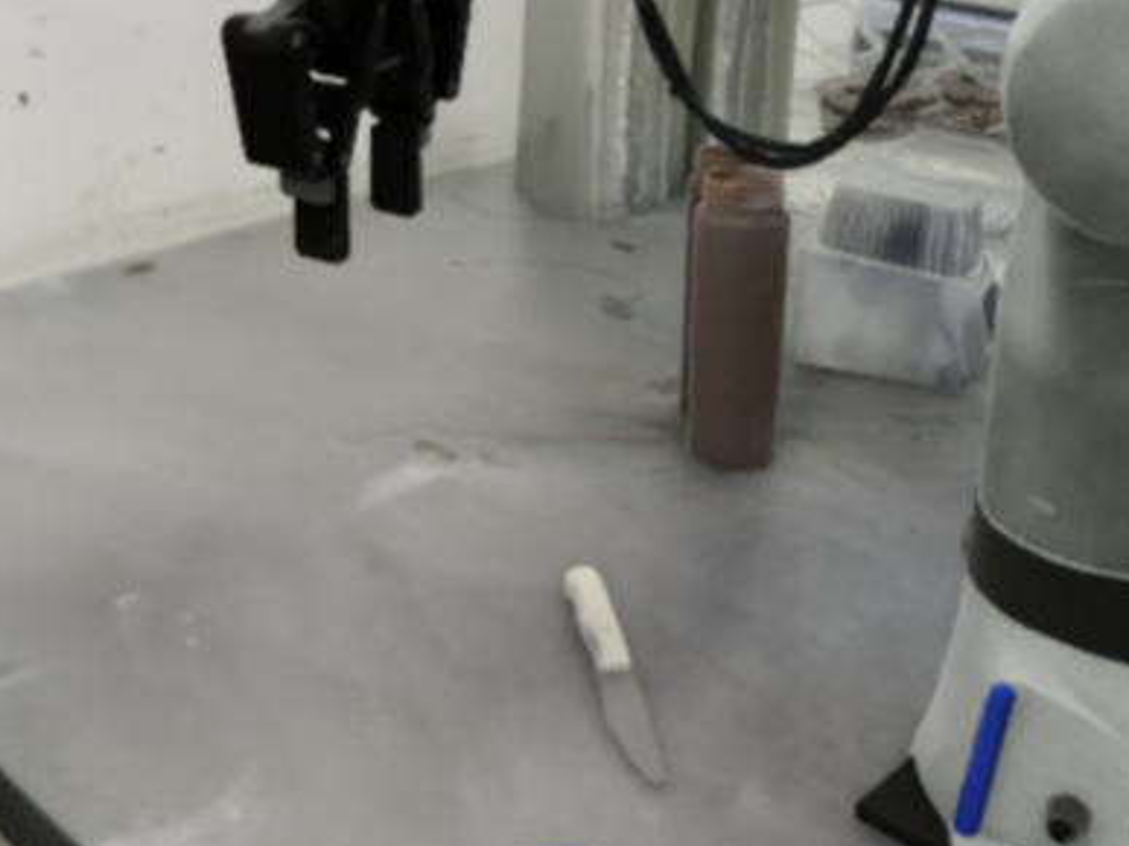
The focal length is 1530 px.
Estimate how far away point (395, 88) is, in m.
0.61
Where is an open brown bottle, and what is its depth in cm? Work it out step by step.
Pixel: (742, 214)
Edge pixels: (728, 471), (746, 166)
Apparent span = sqrt((746 - 728)^2 + (471 - 166)^2) = 306 px
Physical span ≈ 19.3 cm
Distance from the camera = focal length * physical span / apparent span = 1530 * 19.3 / 306 = 96.5 cm
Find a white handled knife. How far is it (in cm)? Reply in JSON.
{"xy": [640, 742], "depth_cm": 70.5}
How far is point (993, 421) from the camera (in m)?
0.62
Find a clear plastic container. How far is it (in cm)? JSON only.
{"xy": [841, 243], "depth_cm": 111.1}
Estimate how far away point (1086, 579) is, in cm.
59.1
